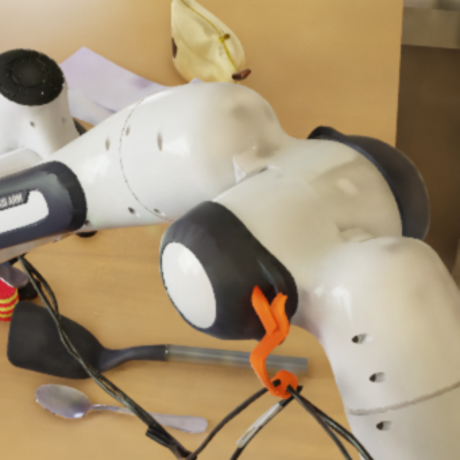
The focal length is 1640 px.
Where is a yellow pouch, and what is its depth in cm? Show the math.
Location: (190, 26)
Endpoints: (173, 37), (235, 37)
Size in the image = 235 - 173 = 62 px
Actual size ≈ 8.3 cm
Depth = focal length · actual size / size in the image = 1640 · 8.3 / 62 = 219.5 cm
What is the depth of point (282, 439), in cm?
177.9
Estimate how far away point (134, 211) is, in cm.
134.7
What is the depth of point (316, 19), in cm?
222.4
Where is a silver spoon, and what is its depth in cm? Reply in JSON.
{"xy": [69, 404], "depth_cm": 181.1}
